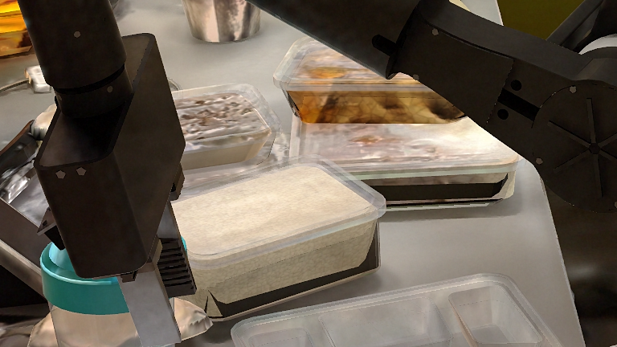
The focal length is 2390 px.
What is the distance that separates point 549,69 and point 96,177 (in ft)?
0.828

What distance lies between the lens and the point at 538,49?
1235mm

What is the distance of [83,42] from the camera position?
130.2 cm

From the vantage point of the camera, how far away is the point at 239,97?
191.5 centimetres

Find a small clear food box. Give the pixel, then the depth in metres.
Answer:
(295, 95), 1.894 metres

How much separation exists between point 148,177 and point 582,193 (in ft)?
0.837

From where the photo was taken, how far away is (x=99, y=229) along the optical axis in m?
1.303

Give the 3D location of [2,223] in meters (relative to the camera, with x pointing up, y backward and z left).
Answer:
(-0.036, -1.735, 0.222)

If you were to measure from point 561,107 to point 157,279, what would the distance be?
27.7 cm

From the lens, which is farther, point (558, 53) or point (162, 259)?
point (162, 259)

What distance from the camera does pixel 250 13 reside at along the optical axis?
7.225 ft

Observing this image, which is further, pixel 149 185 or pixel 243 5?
pixel 243 5

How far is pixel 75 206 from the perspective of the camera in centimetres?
129.6

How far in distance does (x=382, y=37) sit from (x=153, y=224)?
17.2cm

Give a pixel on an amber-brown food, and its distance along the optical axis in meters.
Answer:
[333,104], 1.893 meters

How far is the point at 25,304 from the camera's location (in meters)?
1.745

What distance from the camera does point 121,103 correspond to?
52.40 inches

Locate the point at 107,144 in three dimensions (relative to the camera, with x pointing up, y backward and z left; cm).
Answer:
(1.6, -129.4, 10.9)

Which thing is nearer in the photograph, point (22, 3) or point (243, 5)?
point (22, 3)
